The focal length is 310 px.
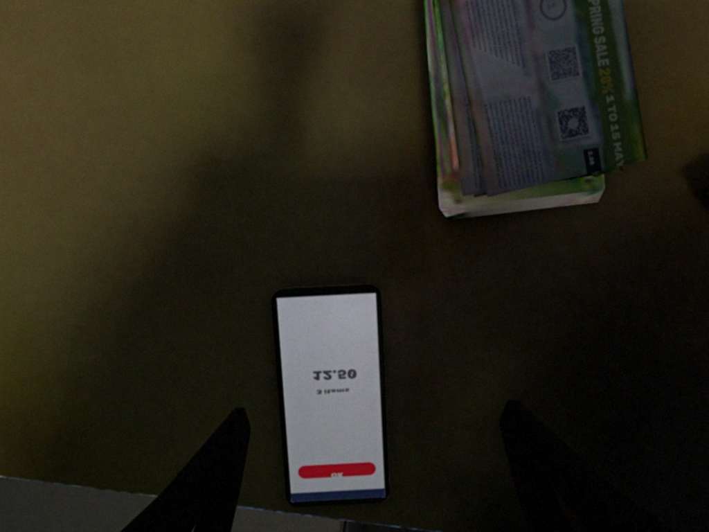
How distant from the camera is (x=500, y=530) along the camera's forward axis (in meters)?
0.236

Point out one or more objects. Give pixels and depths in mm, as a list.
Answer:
- phone [318, 460]: 220 mm

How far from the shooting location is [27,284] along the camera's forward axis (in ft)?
0.711

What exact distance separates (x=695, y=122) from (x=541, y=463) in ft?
0.879

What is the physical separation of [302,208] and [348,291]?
0.215 ft

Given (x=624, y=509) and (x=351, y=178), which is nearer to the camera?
(x=624, y=509)

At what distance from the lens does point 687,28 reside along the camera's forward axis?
0.206 meters

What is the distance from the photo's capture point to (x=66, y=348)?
0.724 feet

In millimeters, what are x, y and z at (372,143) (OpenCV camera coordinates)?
(12, -84, 210)

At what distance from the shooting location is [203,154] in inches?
8.27

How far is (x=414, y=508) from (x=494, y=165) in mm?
252

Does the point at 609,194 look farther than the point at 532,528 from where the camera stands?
Yes

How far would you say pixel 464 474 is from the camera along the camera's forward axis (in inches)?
9.12

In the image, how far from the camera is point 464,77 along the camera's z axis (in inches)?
7.30

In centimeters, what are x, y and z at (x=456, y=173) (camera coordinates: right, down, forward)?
(6.4, -5.8, 19.5)

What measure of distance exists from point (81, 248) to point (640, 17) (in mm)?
409

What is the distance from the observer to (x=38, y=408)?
224 mm

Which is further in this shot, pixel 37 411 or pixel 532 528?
pixel 37 411
